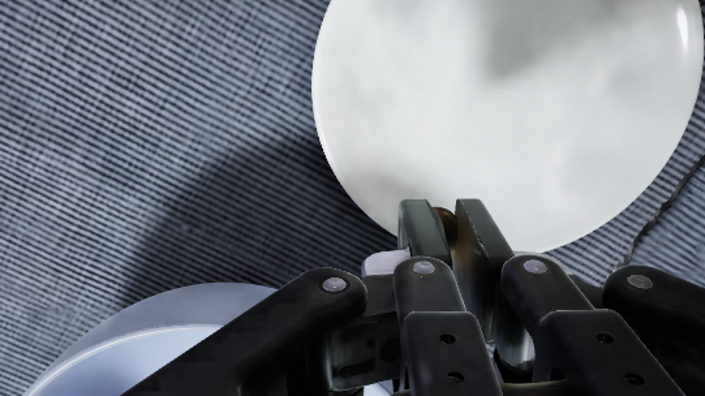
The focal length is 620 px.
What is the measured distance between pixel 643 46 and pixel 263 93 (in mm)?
139

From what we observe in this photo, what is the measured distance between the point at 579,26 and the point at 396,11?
0.219ft

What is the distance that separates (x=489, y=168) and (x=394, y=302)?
0.132m

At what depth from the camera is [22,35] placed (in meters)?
0.219

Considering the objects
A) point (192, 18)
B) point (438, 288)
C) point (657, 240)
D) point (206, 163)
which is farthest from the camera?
point (657, 240)

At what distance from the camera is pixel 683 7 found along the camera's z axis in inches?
8.52

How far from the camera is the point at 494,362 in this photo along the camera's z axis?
133 millimetres

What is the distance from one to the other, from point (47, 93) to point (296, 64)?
9.4 centimetres

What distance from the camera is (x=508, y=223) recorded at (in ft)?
0.812

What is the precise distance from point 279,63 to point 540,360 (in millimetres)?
156

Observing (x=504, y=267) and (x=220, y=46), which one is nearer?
(x=504, y=267)

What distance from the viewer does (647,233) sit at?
0.259 m

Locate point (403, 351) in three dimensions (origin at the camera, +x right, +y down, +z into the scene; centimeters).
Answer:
(0.8, 2.5, 10.4)

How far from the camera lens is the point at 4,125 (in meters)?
0.229

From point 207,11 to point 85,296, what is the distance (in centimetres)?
13.1

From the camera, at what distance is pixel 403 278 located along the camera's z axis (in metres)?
0.120

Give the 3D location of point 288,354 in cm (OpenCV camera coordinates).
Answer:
(-1.1, 2.6, 10.4)

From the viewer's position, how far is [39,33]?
219 mm

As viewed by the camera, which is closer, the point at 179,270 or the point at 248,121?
the point at 248,121

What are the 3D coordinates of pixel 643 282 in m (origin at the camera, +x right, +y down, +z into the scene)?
(0.055, 0.016, 0.119)

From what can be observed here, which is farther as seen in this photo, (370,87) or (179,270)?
(179,270)

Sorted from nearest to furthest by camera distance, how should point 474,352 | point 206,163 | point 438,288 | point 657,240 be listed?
point 474,352 < point 438,288 < point 206,163 < point 657,240

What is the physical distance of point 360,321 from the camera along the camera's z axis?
0.117m
